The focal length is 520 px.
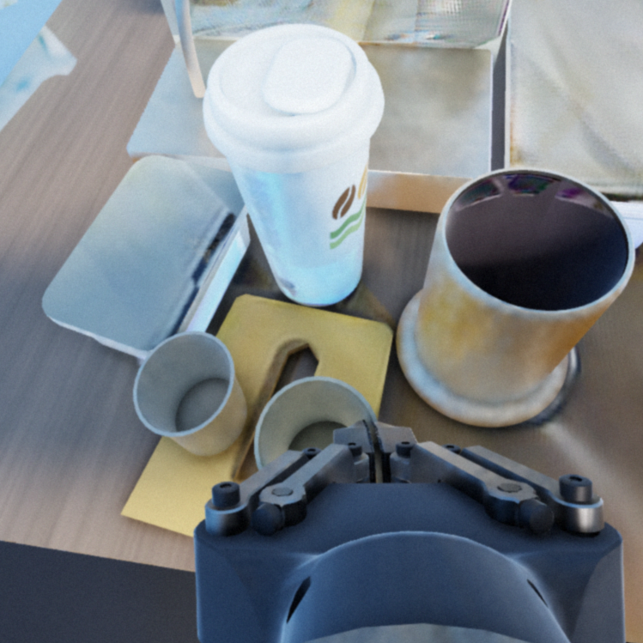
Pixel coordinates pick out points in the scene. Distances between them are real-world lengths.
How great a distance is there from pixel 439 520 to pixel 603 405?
0.265 m

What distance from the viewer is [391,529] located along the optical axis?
12.0 cm

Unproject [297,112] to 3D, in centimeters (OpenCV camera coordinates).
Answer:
(-1.1, -9.2, 22.0)

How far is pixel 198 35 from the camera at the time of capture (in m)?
0.454

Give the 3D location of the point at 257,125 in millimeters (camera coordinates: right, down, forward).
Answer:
(-29, -87, 220)

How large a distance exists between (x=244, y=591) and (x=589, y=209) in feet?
0.810

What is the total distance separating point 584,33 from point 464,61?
9.1 cm

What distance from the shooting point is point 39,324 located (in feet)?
1.281

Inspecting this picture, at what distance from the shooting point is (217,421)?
11.30 inches

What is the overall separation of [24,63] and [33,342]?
1.193 feet

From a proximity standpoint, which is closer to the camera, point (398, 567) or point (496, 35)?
point (398, 567)

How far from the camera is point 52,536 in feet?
1.061

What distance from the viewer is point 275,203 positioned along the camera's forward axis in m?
0.267

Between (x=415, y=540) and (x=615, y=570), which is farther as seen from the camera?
(x=615, y=570)

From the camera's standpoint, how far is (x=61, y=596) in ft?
3.255

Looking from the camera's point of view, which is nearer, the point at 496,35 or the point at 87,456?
the point at 87,456

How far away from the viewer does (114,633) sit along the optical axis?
37.91 inches
